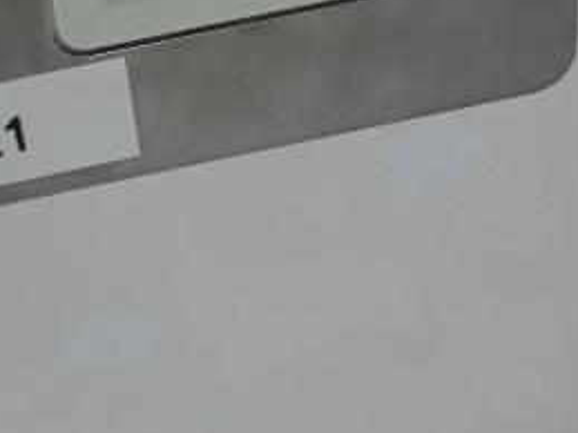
Verify: the spot at pixel x=494, y=353 has smaller depth from the camera than the spot at pixel x=306, y=32.
Nope
I need the actual distance from the spot at pixel x=199, y=63 to the spot at pixel x=306, y=32, not the on-screen one. Measure in centimeters. No need to be exact.
1 centimetre
Is the spot at pixel x=215, y=168 less than 10 centimetres out from the lens?
Nope
What's the straight distance from the spot at pixel x=41, y=297 over to the spot at pixel x=494, y=353 in centimeters? No need to be exact.
6 centimetres
Is the spot at pixel x=271, y=291 in excess of 50 centimetres from the lens?
Nope
Estimate how far the spot at pixel x=271, y=291 lies from the spot at pixel x=108, y=371 in the physical scene. Measure in centimeters. No need to be exact.
2 centimetres
Camera-to-spot at pixel x=108, y=371 range in centimeters? No need to be exact.
20 centimetres
Give me the range from the camera to the spot at pixel x=199, y=63. Measure in centimeters. No need to be exact.
18 centimetres
